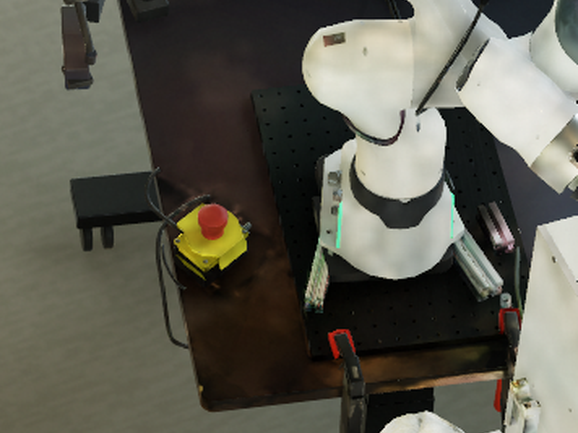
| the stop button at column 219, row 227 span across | 10 centimetres |
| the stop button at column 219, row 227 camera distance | 515 centimetres |
